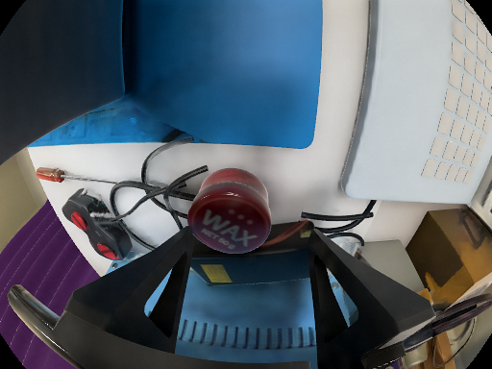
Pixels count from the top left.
Tell me how much farther the gripper must advance to line up with the spot at pixel 218,237. Answer in mm. 13 millimetres
distance from camera to the red round tin at pixel 244,180? Answer in mm. 126 millimetres
Q: fingertip offset to the red handled screwdriver at pixel 54,172 in gripper frame? Answer in mm. 208 millimetres to the left / 22 millimetres up / 41 millimetres forward
gap between jaw tips and the spot at pixel 298,237? Answer in mm. 51 millimetres
Which side of the fingers is the red round tin at pixel 244,180 on, and how far over? Answer in mm. 5 millimetres to the left
What planar nudge makes the fingers point straight at the spot at pixel 381,26? Answer in mm. 73 millimetres to the right / 125 millimetres up
The gripper needs to line up with the spot at pixel 218,237; what side-to-side move does that take? Answer in mm. 22 millimetres to the left
How far forward of the tool tip is the spot at pixel 381,26, along the tool axis? Answer in mm. 23 millimetres
